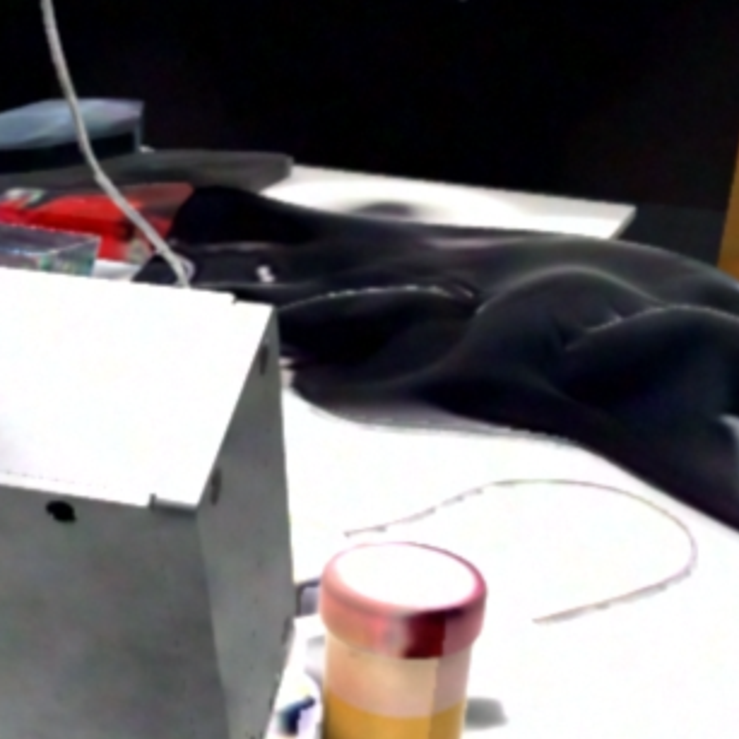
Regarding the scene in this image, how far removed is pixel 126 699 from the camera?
0.649ft

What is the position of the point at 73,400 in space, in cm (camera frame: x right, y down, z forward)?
(-4.2, 0.4, 17.9)

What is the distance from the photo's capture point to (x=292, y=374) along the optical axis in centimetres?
123.1

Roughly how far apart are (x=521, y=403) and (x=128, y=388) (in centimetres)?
99.7

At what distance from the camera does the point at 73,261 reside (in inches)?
60.54

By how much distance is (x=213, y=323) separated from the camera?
0.627 ft

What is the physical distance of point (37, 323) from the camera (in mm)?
191

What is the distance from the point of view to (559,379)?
48.36 inches

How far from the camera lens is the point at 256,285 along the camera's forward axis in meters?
1.466

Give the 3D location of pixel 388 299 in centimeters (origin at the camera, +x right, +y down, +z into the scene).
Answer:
(1.9, -7.0, 132.7)

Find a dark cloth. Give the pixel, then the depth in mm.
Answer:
(566, 306), 1335 mm

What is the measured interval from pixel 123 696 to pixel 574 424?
969 mm

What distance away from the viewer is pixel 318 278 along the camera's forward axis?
1490 millimetres

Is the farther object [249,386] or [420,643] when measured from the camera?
[420,643]

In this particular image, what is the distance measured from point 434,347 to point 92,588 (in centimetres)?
110.6

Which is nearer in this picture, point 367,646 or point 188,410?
point 188,410

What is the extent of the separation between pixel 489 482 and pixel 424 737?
46.4 centimetres
